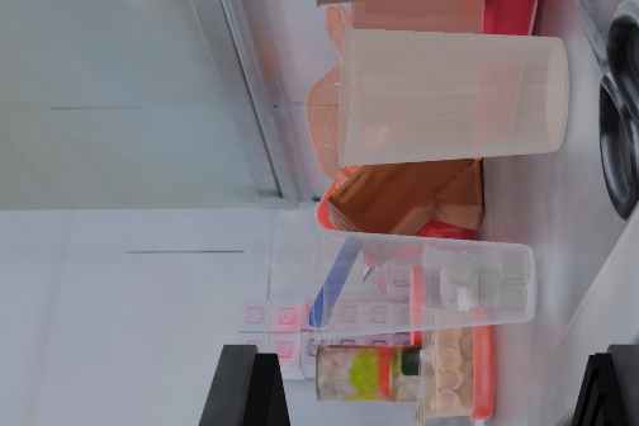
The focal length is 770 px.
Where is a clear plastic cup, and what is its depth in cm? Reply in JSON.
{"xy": [432, 283], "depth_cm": 54.5}
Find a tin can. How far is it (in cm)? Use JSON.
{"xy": [373, 363], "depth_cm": 109.8}
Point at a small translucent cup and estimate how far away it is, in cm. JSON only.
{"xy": [402, 99], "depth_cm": 43.2}
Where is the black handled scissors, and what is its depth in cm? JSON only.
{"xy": [623, 83], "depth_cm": 30.0}
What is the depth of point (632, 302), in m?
0.271
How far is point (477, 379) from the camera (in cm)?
83.0
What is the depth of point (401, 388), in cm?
109.7
